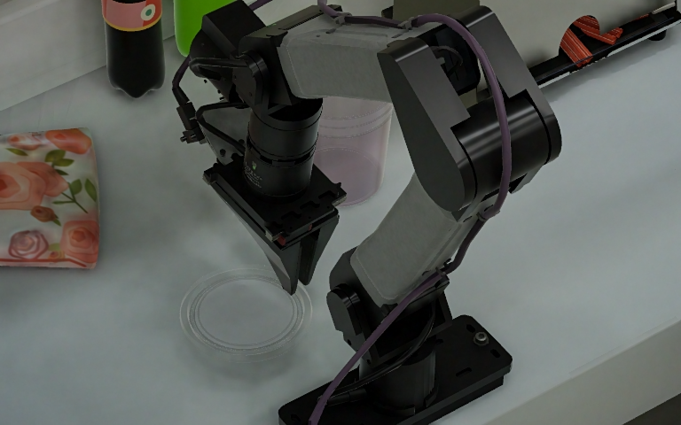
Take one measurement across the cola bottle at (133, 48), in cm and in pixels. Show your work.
Physical span ≈ 5.4 cm
Opposite edges: (106, 50), (163, 46)
Span in pixels = sqrt((163 - 106)^2 + (50 - 46)^2) = 57 px
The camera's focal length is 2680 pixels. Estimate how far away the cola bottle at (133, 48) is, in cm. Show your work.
Distance from the camera = focal length * physical span / span in pixels = 2680 * 5.4 / 57 = 253.9 cm
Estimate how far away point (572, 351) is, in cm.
229.7
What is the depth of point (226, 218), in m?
2.411
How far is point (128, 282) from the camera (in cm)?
235.2
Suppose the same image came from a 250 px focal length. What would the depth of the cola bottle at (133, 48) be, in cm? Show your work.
Distance from the camera = focal length * physical span / span in pixels = 250 * 5.4 / 57 = 23.7 cm
